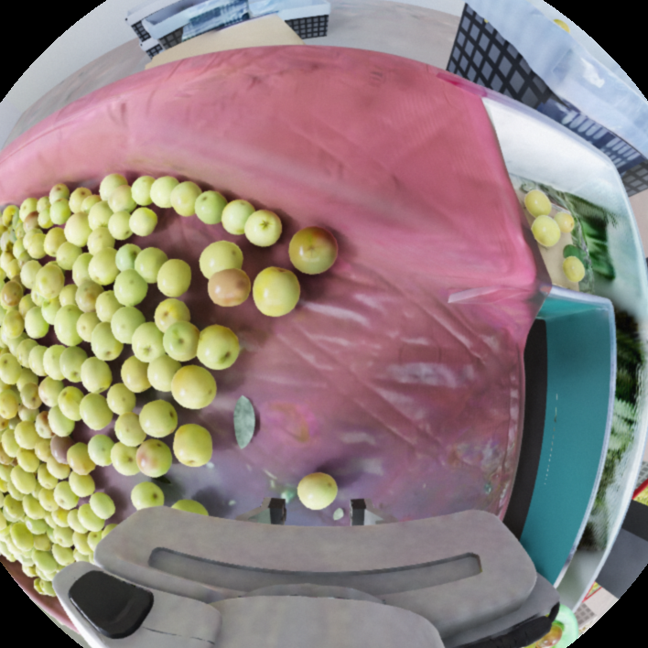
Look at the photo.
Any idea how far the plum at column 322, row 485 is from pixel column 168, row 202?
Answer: 28.4 centimetres
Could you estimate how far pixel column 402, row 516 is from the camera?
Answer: 22.0 centimetres
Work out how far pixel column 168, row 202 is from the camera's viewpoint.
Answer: 21.3 centimetres
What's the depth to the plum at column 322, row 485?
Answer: 19.1 centimetres
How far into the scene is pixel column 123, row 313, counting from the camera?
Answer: 18.8 centimetres
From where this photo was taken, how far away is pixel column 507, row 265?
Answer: 15.1 centimetres
